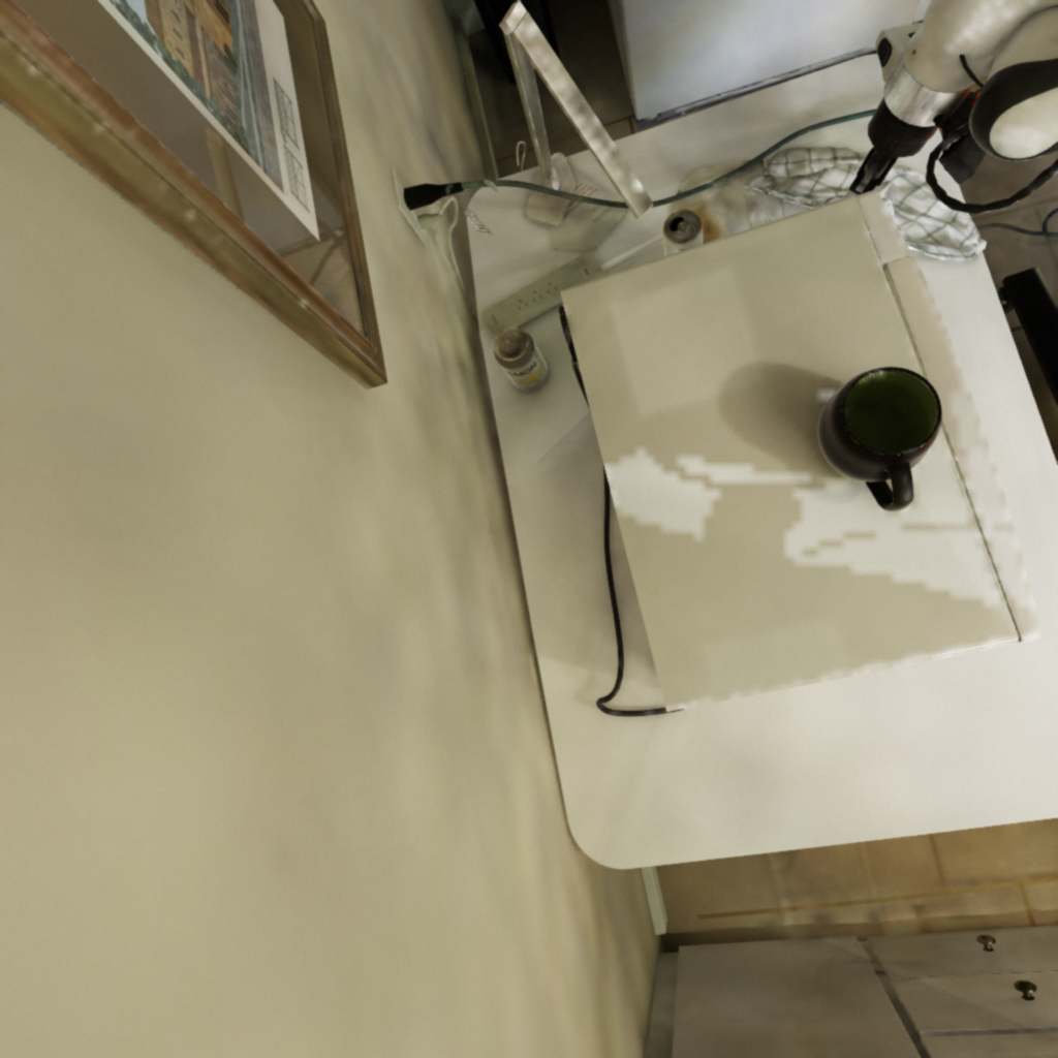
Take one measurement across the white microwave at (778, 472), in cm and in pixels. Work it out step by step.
Physical size: about 52.0 cm
Edges: (731, 234), (821, 681)
Size in pixels = sqrt((821 - 731)^2 + (681 - 234)^2) = 456 px
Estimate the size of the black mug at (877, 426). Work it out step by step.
Physical size: about 11.2 cm
Edges: (858, 480), (900, 367)
Size in pixels = sqrt((900 - 858)^2 + (480 - 367)^2) = 121 px
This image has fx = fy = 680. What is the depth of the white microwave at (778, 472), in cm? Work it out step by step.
Distance from the camera = focal length * physical size / size in pixels = 680 * 52.0 / 456 = 77.5 cm
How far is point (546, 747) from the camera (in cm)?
104.9
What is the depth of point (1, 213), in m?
0.319
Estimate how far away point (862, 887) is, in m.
1.584
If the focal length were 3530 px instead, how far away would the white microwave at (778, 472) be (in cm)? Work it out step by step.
Distance from the camera = focal length * physical size / size in pixels = 3530 * 52.0 / 456 = 402.5 cm
